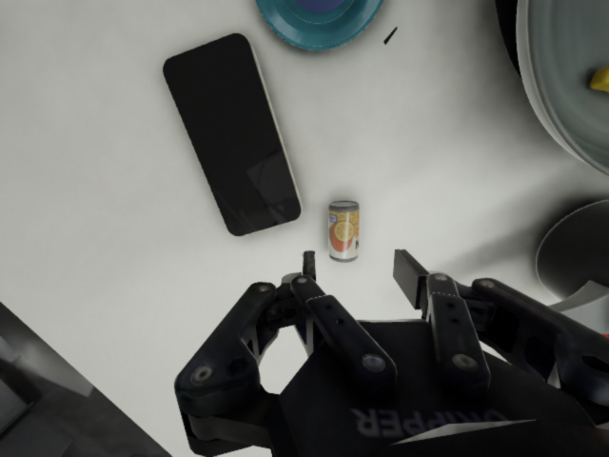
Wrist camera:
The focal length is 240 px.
<question>Any idea how far the black smartphone near x=219, y=132 is from the small toy can near x=348, y=228? Use cm. Roughly is fine.</question>
<answer>13 cm</answer>
<question>Please determine how far apart pixel x=524, y=324 and pixel x=312, y=266 are. Use cm. Roughly is fine.</question>
<answer>9 cm</answer>
<question>the depth at pixel x=482, y=381? Use cm. Roughly is fine.</question>
<answer>6 cm</answer>
<question>the depth at the black smartphone near x=219, y=132? Use cm. Roughly is fine.</question>
<answer>19 cm</answer>
